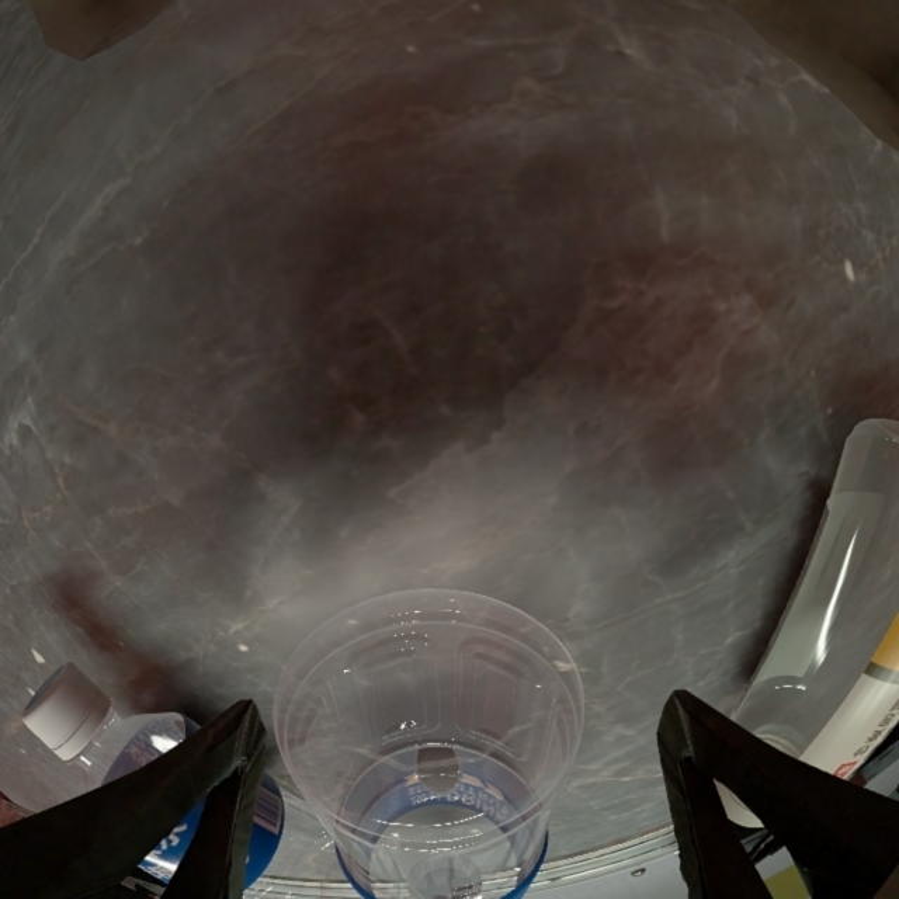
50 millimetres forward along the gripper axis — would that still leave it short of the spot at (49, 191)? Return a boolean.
false
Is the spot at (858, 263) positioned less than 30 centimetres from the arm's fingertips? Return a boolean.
true
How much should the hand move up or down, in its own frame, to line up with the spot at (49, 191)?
12.7 centimetres up
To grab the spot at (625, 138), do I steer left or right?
right
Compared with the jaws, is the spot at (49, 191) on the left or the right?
left
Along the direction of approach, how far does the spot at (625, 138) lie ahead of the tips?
2.8 centimetres
